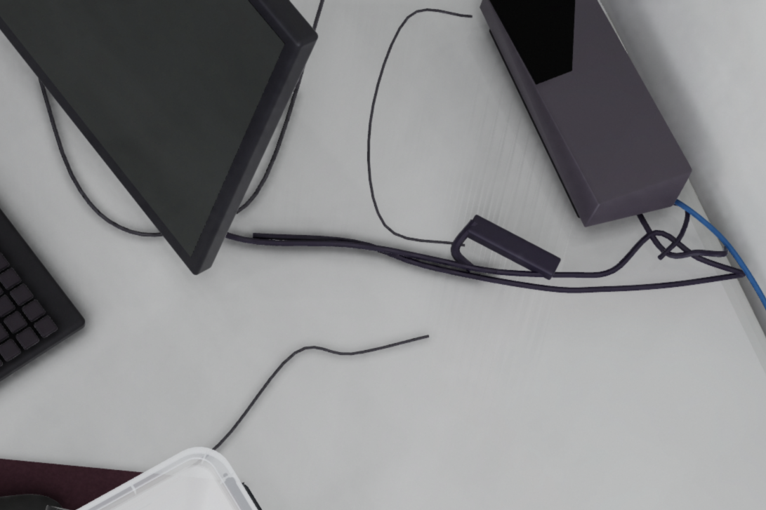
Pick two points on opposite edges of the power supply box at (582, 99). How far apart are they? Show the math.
Physical span: about 11.8 cm
Opposite edges: (533, 124), (638, 73)
Span in the image = sqrt((638 - 533)^2 + (124 - 73)^2) = 117 px
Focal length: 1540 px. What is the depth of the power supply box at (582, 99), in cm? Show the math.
Distance = focal length * physical span / span in the image = 1540 * 11.8 / 117 = 155.3 cm
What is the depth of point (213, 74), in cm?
122.5
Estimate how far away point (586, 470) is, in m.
1.44
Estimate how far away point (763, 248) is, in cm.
150.8
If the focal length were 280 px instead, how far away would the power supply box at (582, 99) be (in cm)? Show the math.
Distance = focal length * physical span / span in the image = 280 * 11.8 / 117 = 28.2 cm
